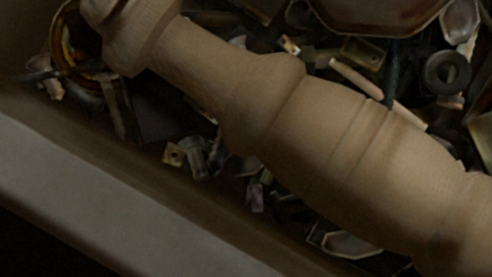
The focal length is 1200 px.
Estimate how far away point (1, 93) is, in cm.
28.0
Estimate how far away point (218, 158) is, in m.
0.305
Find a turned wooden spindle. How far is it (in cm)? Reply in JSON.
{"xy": [392, 165], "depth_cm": 27.0}
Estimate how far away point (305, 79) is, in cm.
28.1
